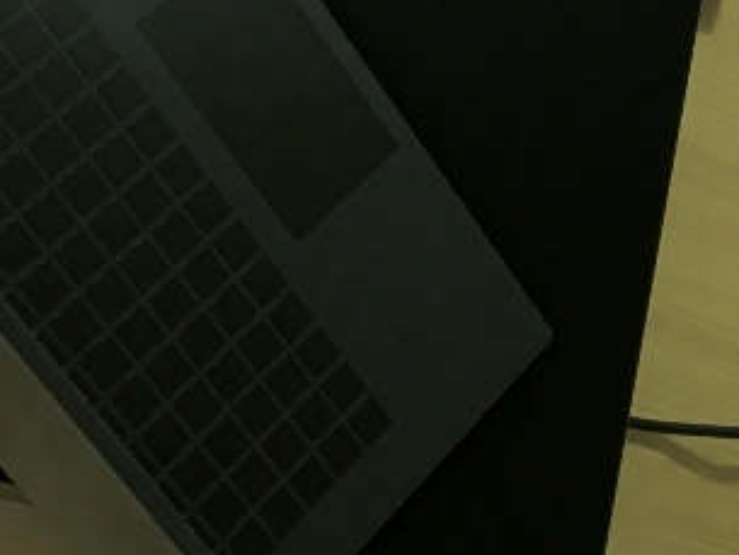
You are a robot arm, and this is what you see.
Estimate how far the surface at column 371, row 175 lies from the surface at column 386, row 197 in the physical scene. Measure in mm.
Answer:
approx. 11 millimeters
How far back from the lens is the surface at column 175, row 132 (mm)?
Answer:
approx. 631 millimeters
What's the range from the camera to the surface at column 369, row 56 (mm)?
Answer:
approx. 703 millimeters
distance from camera to the surface at column 371, row 175 (mm)?
Answer:
approx. 679 millimeters
Next, the distance between the surface at column 369, row 56 and the surface at column 175, row 132. Measure in mm.
Answer:
approx. 112 millimeters
Please tell me the depth of the surface at column 318, row 350 as seen from the camera. Measure in mm.
Answer:
approx. 654 millimeters
